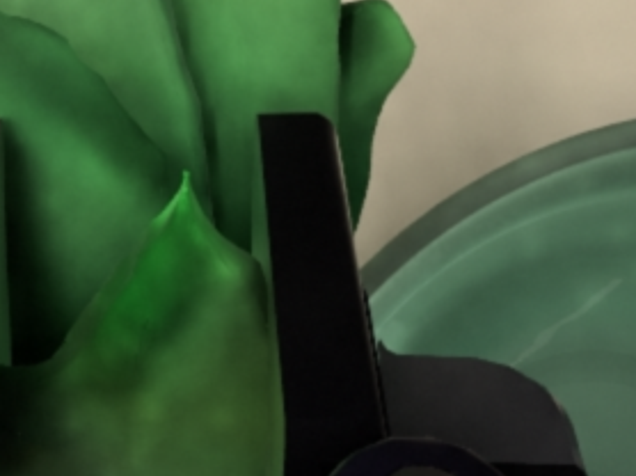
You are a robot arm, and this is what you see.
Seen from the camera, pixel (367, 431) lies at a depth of 9.2 cm.
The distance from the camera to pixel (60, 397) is 10.9 cm.
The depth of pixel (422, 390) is 9.8 cm.
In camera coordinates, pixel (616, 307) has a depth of 30.0 cm.
